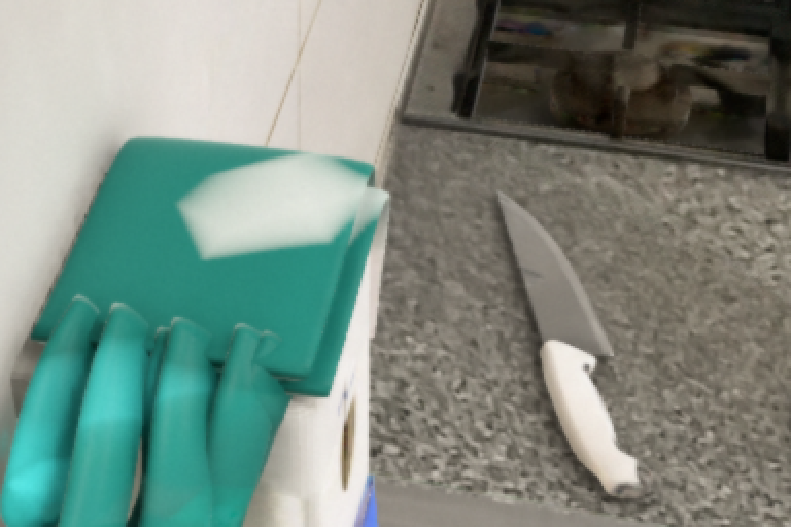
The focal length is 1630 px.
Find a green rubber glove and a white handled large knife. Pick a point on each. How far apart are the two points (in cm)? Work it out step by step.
Green rubber glove: pixel (211, 274), depth ≈ 49.3 cm
White handled large knife: pixel (596, 441), depth ≈ 105.3 cm
Difference in the image plane ≈ 25.9 cm
Depth difference = 105.3 − 49.3 = 56.0 cm
Distance = √(difference in the image plane² + depth difference²) = √(25.9² + 56.0²) = 61.7 cm
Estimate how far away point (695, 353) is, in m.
1.136
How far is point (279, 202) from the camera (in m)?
0.514
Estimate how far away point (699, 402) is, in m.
1.104
